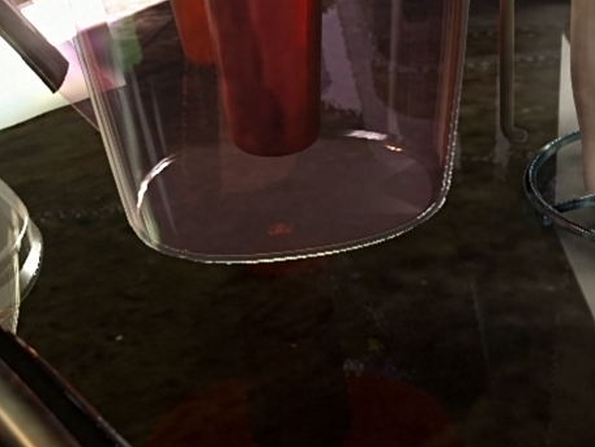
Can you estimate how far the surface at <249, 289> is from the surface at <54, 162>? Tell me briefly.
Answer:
Somewhere around 0.172 metres.
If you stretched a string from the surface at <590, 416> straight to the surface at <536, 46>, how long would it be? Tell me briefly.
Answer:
The distance is about 0.338 metres.
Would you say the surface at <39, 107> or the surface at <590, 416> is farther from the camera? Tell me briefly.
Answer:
The more distant is the surface at <39, 107>.
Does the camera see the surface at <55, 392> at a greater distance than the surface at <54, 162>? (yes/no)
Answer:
No
